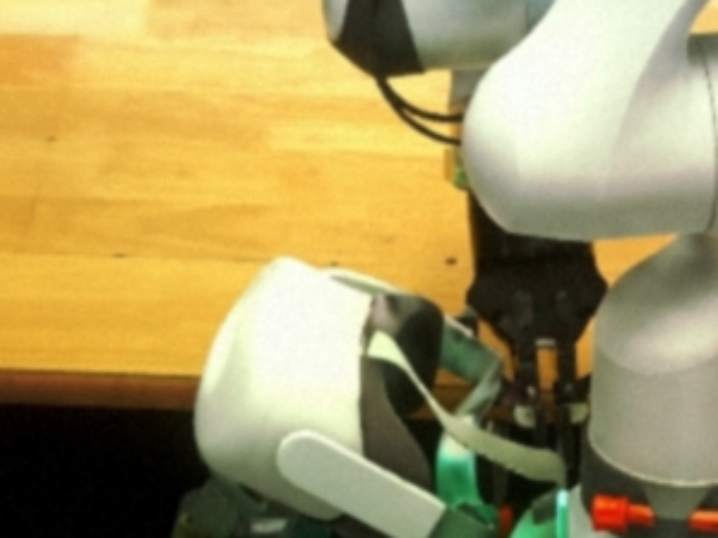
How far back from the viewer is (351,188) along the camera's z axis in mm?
3364

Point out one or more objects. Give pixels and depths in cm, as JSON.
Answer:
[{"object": "white rounded casing", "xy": [272, 421], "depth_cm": 277.5}]

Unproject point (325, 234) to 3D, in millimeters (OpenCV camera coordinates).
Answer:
(-23, -24, 3313)

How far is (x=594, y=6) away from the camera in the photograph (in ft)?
8.581

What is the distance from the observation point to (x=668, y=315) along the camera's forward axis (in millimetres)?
2703

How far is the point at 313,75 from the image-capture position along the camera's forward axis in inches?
137.80

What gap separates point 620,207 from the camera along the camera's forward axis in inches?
103.78

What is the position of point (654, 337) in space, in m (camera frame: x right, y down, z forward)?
(0.163, 0.038, 2.701)

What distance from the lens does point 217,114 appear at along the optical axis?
11.331 feet

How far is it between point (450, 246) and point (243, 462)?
54.0 centimetres

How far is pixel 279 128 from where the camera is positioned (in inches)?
135.26

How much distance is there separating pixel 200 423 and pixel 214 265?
0.462 metres

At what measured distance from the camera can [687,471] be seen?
2730 mm
